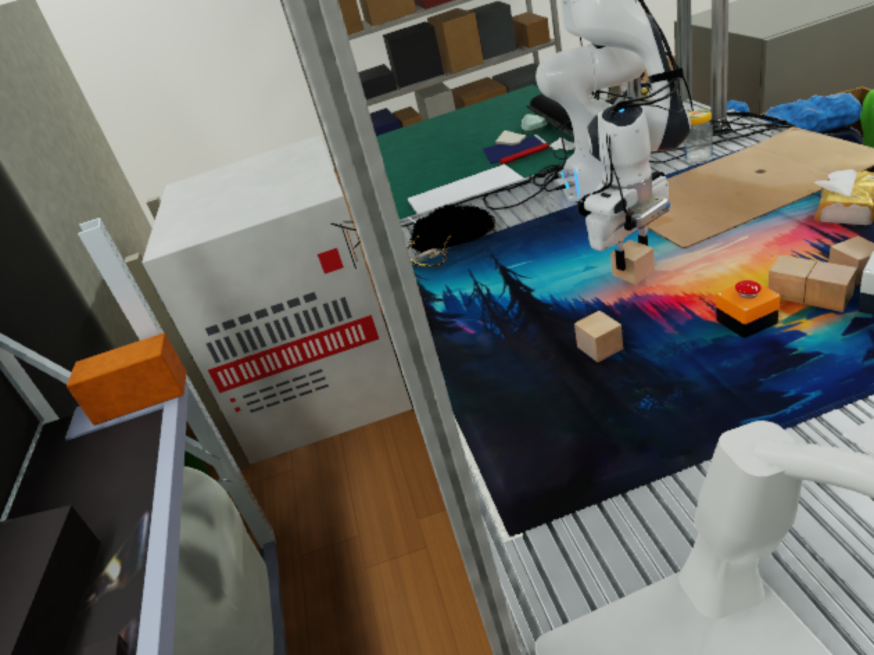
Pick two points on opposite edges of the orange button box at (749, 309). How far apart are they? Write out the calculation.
Actual size: about 9.3 cm
Edge pixels: (737, 283), (759, 331)
Size in the image = sqrt((759 - 737)^2 + (331 - 283)^2) = 53 px
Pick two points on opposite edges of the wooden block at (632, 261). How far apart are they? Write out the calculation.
Actual size: about 9.2 cm
Edge pixels: (632, 240), (632, 283)
Size in the image = 283 - 240 = 43 px
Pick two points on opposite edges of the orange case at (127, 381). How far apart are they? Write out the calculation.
Actual size: about 16.0 cm
Edge pixels: (116, 348), (137, 410)
Size in the image = sqrt((137 - 116)^2 + (410 - 348)^2) = 65 px
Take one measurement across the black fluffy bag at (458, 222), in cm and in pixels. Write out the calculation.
Actual size: about 20.9 cm
Edge pixels: (416, 251), (482, 207)
Size in the image = sqrt((482 - 416)^2 + (251 - 207)^2) = 79 px
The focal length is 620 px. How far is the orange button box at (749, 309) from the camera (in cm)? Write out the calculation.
Depth = focal length * actual size / size in the image = 620 * 9.3 / 53 = 108.8 cm
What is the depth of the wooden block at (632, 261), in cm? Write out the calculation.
Depth = focal length * actual size / size in the image = 620 * 9.2 / 43 = 132.7 cm
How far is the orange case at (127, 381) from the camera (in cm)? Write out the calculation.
Depth = focal length * actual size / size in the image = 620 * 16.0 / 65 = 152.6 cm
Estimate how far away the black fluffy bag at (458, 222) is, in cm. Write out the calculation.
Depth = focal length * actual size / size in the image = 620 * 20.9 / 79 = 164.0 cm
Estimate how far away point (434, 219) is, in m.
1.67
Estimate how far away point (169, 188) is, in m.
2.38
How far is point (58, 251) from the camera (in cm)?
207.3
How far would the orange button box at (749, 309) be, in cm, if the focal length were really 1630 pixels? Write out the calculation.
Depth = focal length * actual size / size in the image = 1630 * 9.3 / 53 = 286.0 cm
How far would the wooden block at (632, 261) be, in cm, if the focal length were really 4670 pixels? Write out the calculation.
Depth = focal length * actual size / size in the image = 4670 * 9.2 / 43 = 999.2 cm
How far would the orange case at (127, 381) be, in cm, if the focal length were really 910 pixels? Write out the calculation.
Depth = focal length * actual size / size in the image = 910 * 16.0 / 65 = 224.0 cm
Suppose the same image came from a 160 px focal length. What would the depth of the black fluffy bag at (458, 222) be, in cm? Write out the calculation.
Depth = focal length * actual size / size in the image = 160 * 20.9 / 79 = 42.3 cm
